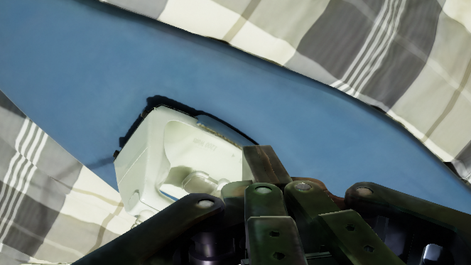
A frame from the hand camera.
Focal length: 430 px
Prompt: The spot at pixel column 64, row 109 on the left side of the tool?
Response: yes

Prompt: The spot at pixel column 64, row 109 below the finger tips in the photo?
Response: no

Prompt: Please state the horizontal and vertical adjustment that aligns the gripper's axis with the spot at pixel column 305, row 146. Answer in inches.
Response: 5 in to the right, then 4 in down

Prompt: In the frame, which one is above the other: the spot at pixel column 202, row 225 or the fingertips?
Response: the fingertips

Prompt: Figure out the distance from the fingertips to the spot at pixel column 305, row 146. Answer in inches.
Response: 13 in

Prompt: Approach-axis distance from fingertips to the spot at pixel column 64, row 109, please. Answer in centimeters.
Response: 31 cm

